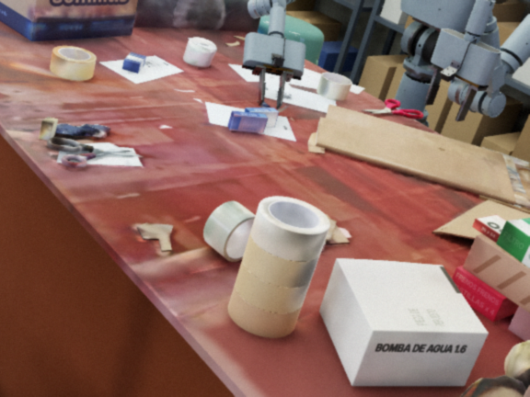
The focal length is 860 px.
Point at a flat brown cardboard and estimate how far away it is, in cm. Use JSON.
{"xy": [491, 172], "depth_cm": 207.6}
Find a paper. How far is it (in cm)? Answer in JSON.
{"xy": [109, 157], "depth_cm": 173.5}
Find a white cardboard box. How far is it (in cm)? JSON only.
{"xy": [376, 339], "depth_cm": 121.6}
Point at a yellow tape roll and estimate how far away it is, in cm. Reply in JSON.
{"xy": [64, 67], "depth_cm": 205.5}
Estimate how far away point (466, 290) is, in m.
1.535
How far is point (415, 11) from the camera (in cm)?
259.0
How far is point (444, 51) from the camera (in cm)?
205.0
